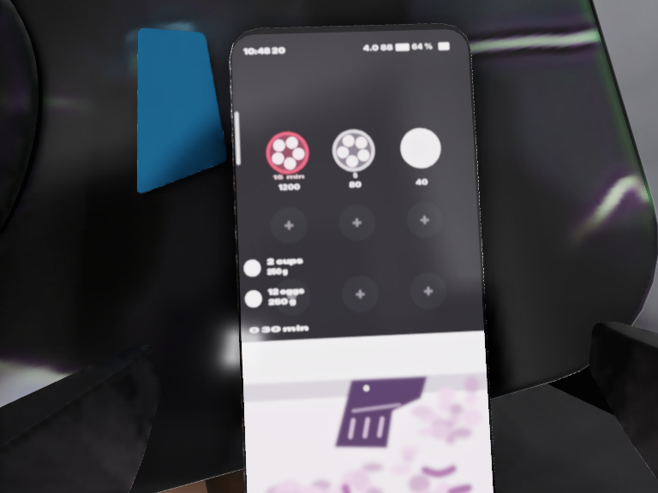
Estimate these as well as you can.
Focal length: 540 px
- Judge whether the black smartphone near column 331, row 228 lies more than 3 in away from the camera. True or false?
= True
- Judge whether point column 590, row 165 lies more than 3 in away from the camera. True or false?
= True
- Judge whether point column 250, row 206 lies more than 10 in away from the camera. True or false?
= False
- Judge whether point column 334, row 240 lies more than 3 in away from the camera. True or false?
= True
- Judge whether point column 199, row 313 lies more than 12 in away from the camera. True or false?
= False
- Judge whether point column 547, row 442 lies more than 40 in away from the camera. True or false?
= False
